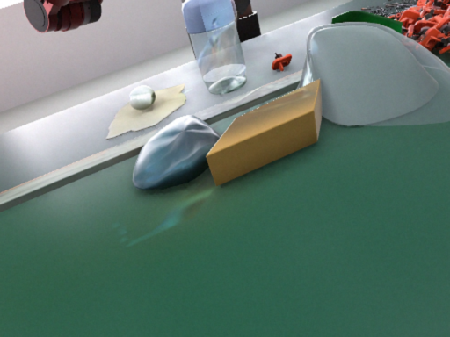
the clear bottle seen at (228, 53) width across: 3.1 inches.
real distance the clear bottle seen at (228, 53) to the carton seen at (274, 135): 8.8 inches.
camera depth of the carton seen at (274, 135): 14.3 inches.
